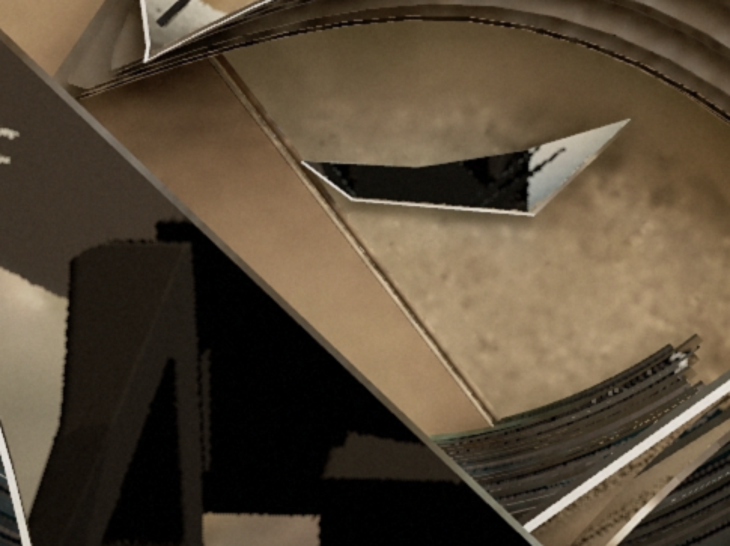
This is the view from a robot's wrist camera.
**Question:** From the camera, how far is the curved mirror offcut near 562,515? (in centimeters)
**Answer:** 12.1

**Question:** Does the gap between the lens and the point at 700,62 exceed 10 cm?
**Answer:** yep

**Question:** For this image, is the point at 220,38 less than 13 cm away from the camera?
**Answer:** nope

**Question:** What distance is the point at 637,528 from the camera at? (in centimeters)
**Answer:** 18.9

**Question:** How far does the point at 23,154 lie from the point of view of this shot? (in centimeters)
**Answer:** 8.0

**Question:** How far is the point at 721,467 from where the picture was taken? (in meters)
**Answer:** 0.195

